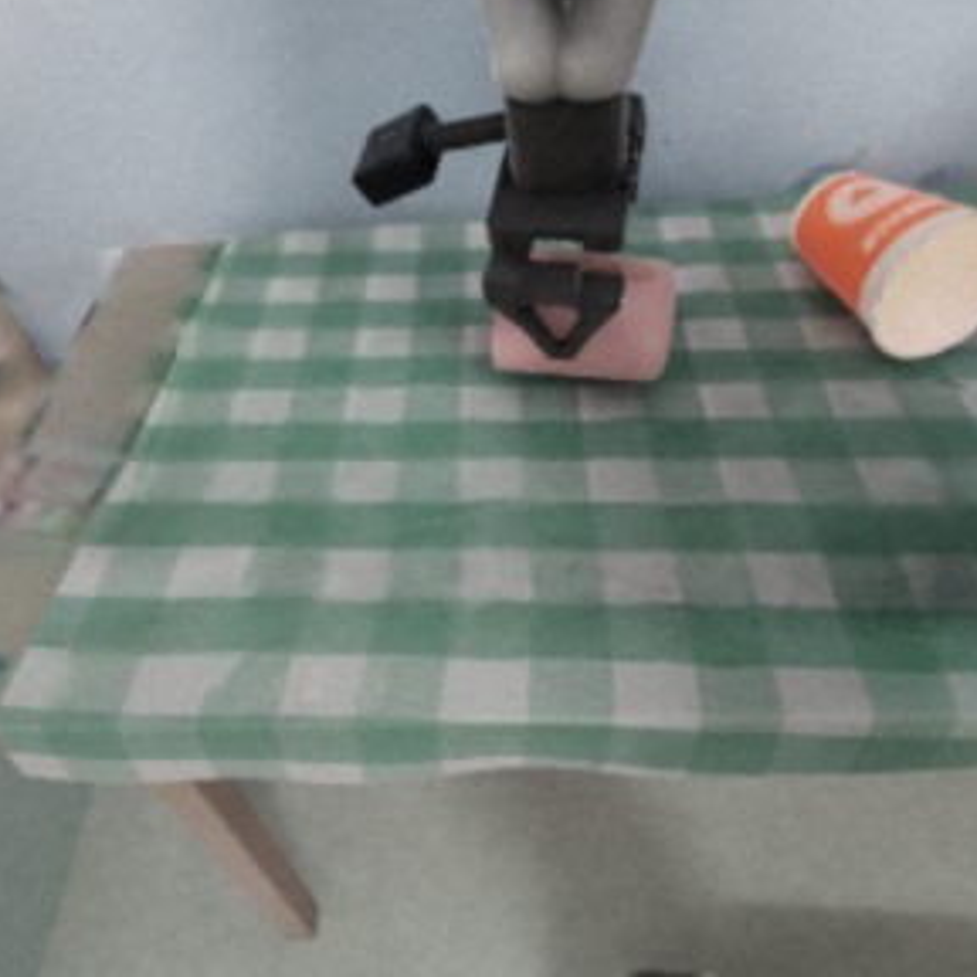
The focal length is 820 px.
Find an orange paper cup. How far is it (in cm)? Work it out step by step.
Location: (975, 262)
Opposite edges: (879, 348), (920, 193)
Size in the image = sqrt((920 - 879)^2 + (348 - 193)^2) = 160 px
Actual size ≈ 9.0 cm
Distance = focal length * actual size / size in the image = 820 * 9.0 / 160 = 46.1 cm
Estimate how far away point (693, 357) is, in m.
0.512
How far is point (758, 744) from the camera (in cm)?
36.4
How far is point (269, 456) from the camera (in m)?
0.488
